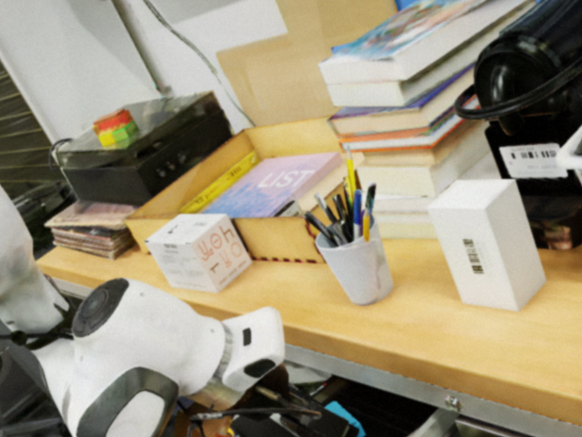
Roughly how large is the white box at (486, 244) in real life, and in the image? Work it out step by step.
True size ≈ 14.1 cm
Edges: (466, 180), (507, 309)
Size in the image = sqrt((507 - 466)^2 + (309 - 180)^2) = 135 px
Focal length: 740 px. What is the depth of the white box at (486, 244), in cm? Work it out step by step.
Depth = focal length * true size / size in the image = 740 * 14.1 / 135 = 77.3 cm
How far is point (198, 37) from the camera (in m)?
2.159
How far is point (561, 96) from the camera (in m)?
0.753
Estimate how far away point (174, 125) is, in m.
1.515
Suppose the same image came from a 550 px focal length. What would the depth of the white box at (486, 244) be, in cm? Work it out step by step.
Depth = focal length * true size / size in the image = 550 * 14.1 / 135 = 57.4 cm
